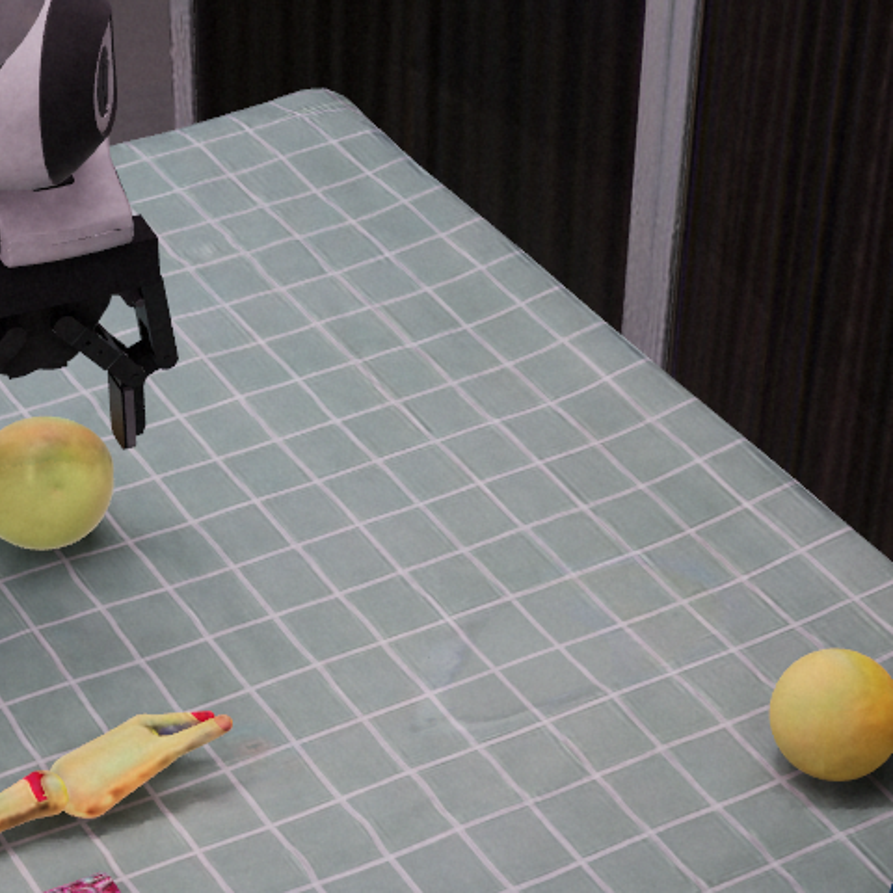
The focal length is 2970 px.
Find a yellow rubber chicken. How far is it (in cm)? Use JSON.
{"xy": [67, 782], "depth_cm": 139.7}
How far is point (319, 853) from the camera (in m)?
1.389
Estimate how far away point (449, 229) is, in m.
1.842
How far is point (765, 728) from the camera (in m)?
1.454
